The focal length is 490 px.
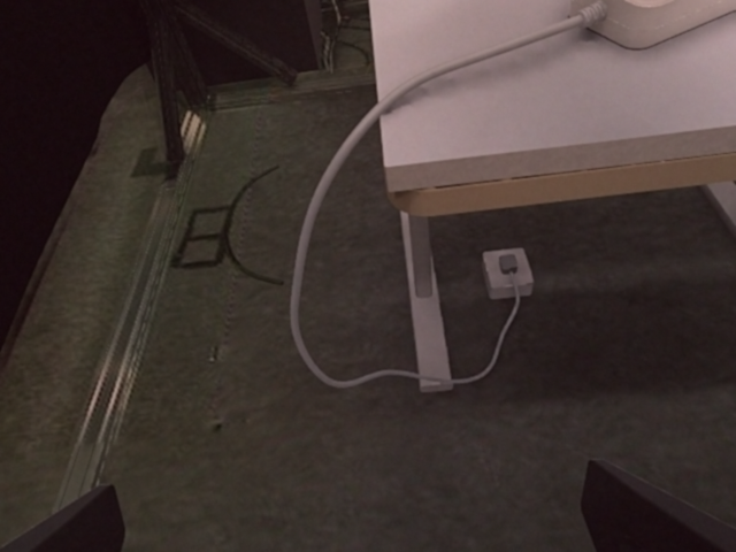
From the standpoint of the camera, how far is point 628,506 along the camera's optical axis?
0.090m

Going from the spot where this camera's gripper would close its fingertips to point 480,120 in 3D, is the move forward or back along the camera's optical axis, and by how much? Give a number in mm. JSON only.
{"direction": "forward", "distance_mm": 180}

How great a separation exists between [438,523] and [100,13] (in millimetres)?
1431

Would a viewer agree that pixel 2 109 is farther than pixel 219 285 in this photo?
No

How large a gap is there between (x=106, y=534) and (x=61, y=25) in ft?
4.408

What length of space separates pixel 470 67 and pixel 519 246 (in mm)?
868

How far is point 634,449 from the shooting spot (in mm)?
838

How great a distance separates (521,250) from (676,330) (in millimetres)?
335

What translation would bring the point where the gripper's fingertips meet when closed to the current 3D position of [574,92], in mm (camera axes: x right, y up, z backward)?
(125, 155, -185)

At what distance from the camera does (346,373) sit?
995 millimetres

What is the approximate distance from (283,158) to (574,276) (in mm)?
873

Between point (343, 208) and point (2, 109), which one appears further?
point (343, 208)

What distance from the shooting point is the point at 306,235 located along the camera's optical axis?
0.338 meters

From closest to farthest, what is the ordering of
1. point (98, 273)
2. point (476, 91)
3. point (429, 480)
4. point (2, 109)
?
point (476, 91)
point (429, 480)
point (2, 109)
point (98, 273)

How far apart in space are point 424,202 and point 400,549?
27.36 inches

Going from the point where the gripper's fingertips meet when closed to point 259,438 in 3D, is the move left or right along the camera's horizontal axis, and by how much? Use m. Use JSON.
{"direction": "left", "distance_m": 0.205}

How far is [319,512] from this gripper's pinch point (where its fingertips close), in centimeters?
82.2

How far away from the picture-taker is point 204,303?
1155mm

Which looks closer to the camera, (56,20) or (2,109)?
(2,109)

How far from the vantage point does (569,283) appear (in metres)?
1.059

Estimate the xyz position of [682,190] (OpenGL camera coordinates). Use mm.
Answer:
(757, 206, -1180)

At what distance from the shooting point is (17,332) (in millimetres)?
1171

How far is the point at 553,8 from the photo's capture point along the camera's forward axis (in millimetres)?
355

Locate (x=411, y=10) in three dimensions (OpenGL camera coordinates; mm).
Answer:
(33, 205, -380)

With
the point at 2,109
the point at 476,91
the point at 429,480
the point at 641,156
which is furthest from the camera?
the point at 2,109

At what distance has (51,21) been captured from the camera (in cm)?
107.3

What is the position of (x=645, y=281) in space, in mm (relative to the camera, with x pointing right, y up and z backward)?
(588, -11, -1038)
